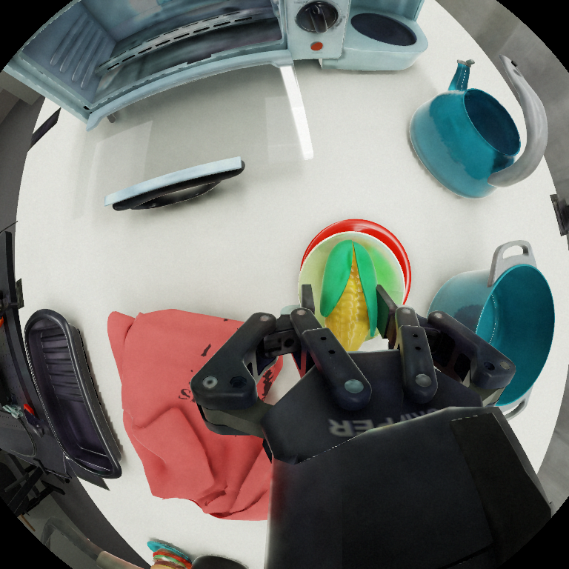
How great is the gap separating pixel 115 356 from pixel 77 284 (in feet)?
0.429

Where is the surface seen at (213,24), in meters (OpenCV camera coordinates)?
(-0.081, -0.293, 0.154)

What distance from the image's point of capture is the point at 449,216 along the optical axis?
203 millimetres

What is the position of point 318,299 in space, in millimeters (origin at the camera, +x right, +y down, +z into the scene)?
(28, 13, 200)

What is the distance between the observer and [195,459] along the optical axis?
152 mm

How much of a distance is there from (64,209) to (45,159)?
15.6 cm

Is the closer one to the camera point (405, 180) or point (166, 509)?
point (405, 180)

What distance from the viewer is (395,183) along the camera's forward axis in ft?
0.679

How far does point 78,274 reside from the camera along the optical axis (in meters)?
0.231

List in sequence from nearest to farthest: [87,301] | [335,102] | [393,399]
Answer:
[393,399] < [335,102] < [87,301]

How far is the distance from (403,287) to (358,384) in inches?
4.83

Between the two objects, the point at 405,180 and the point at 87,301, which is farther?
the point at 87,301

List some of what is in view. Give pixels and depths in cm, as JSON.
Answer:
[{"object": "black baking tray", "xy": [68, 361], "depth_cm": 23.0}, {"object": "teal kettle", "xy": [467, 160], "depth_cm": 15.3}, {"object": "toy corn", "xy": [352, 301], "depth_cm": 15.0}]

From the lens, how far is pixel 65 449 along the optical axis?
0.212m

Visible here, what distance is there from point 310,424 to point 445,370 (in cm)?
8.8

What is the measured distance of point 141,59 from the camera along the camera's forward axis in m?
0.172

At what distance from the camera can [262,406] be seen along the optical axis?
79mm

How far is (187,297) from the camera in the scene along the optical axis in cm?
22.1
